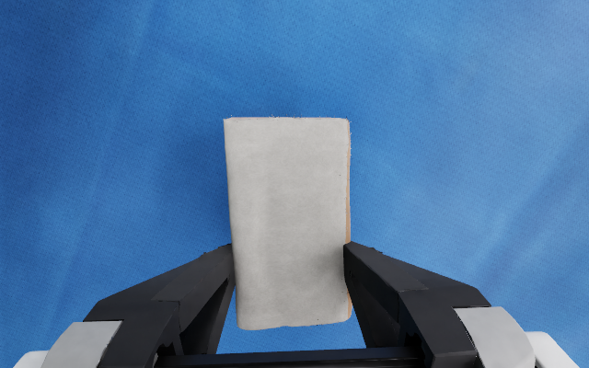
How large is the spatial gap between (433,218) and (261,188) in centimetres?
13.4

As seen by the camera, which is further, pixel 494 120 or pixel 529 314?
pixel 529 314

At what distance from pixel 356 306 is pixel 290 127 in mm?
87

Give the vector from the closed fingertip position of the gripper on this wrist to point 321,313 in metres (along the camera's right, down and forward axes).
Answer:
(0.017, 0.031, -0.009)

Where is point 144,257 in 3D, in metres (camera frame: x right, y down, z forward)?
(-0.109, 0.053, 0.219)

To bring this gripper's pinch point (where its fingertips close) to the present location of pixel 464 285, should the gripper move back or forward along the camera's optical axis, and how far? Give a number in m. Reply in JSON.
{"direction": "back", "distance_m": 0.068}

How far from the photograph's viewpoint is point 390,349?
3.38 inches

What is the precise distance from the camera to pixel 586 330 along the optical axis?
0.759 feet

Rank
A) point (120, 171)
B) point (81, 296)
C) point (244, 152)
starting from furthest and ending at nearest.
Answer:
point (81, 296) → point (120, 171) → point (244, 152)

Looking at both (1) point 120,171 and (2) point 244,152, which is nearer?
(2) point 244,152

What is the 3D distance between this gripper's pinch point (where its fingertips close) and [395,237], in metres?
0.091

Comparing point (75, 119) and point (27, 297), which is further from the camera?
point (27, 297)

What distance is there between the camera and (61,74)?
0.190 meters

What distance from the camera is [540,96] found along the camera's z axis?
0.192m

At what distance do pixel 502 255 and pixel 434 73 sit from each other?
0.455ft

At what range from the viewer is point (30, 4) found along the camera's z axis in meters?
0.181

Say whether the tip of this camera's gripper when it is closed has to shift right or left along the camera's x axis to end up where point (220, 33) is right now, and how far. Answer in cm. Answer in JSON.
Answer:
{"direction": "left", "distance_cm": 4.2}

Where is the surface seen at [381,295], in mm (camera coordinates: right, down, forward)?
(30, 38, 104)

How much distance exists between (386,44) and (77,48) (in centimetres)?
19.0

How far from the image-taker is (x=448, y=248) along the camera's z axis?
0.709 feet

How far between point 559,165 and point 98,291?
1.104 ft

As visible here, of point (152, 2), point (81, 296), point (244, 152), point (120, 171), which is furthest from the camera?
point (81, 296)

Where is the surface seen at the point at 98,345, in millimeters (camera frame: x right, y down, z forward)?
(-50, 41, 77)

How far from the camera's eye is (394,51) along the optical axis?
186 millimetres

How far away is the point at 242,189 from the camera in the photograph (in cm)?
14.0

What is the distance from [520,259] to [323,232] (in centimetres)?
16.8

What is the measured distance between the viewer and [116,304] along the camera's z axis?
0.089 meters
